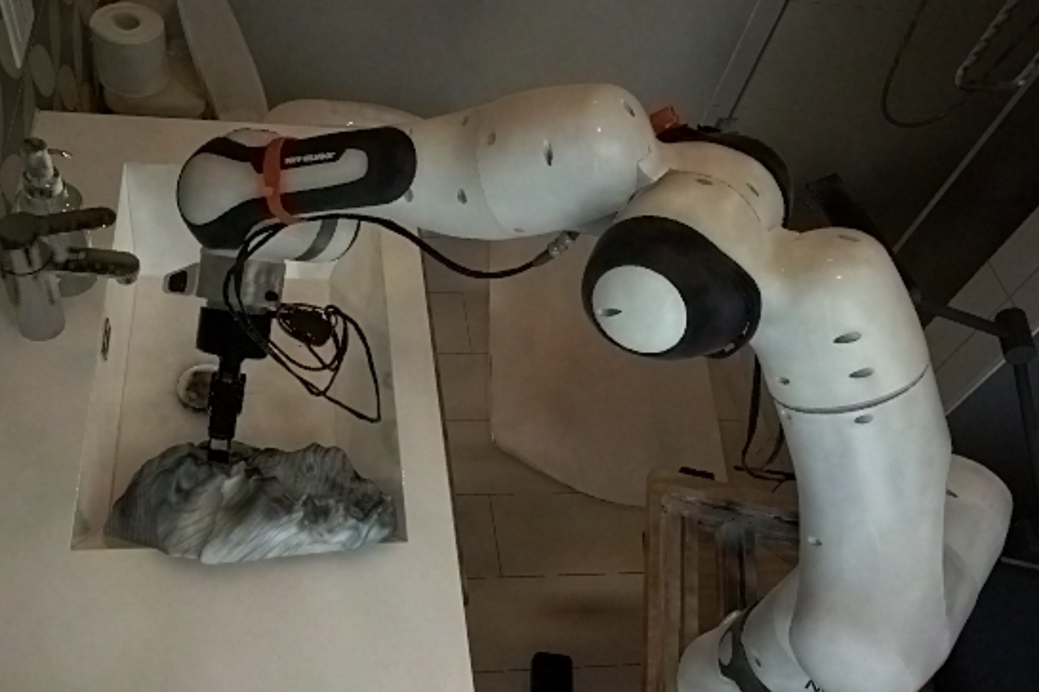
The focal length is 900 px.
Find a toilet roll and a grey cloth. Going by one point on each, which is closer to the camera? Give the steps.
Toilet roll: at (136, 44), depth ≈ 146.6 cm
Grey cloth: at (315, 515), depth ≈ 88.5 cm
Compare the depths: 88.5 < 146.6
Closer to the camera: grey cloth
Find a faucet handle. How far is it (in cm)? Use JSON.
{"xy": [18, 244], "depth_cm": 87.8}
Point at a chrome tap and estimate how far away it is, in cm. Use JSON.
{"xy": [33, 307], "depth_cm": 94.7}
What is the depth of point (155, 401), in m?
1.120
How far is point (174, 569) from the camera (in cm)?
86.6
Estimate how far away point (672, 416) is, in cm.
218.3
